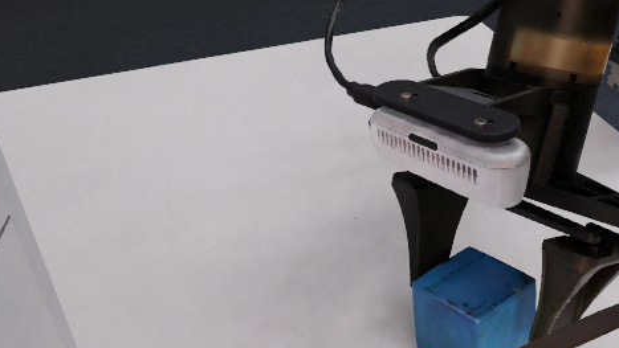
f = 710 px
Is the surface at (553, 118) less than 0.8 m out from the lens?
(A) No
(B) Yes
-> B
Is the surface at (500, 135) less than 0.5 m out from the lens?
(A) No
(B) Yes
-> B
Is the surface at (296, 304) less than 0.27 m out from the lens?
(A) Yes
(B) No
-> B
